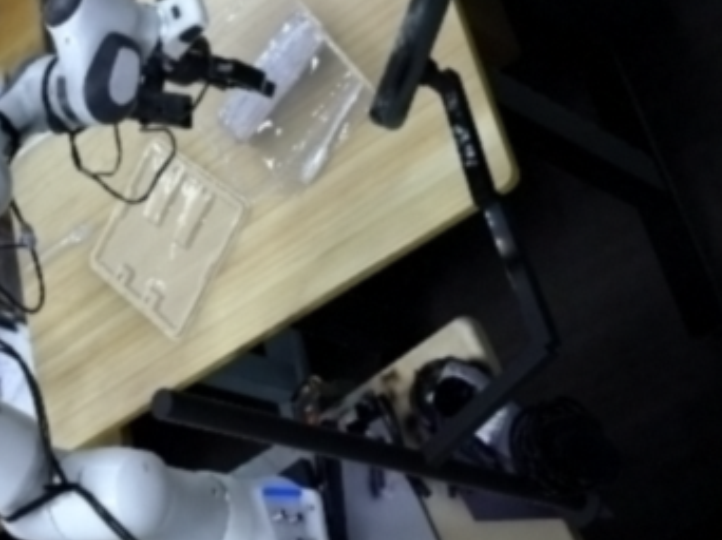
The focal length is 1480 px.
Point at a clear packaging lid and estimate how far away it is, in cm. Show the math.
Pixel: (195, 211)
Edges: (132, 303), (204, 168)
Size in the image = sqrt((204 - 132)^2 + (303 - 168)^2) = 153 px
Actual size: about 23.3 cm
Distance from the camera = focal length * actual size / size in the image = 1480 * 23.3 / 153 = 225.4 cm
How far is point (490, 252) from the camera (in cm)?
290.6
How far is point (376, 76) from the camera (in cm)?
202.5
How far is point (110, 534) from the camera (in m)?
1.684
